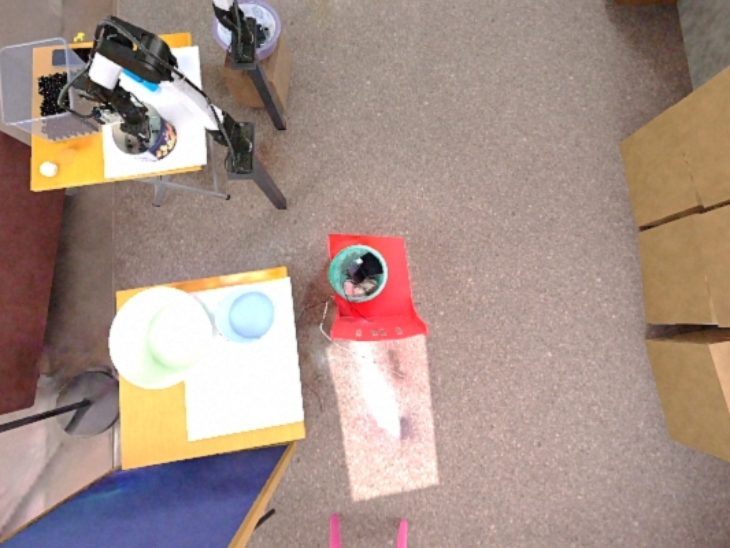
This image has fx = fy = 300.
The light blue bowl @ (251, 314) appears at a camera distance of 1.10 metres.
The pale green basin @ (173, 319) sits 1.11 metres from the camera.
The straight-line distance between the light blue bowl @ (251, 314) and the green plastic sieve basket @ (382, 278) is 0.53 metres.
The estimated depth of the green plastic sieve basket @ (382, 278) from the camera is 1.28 metres.
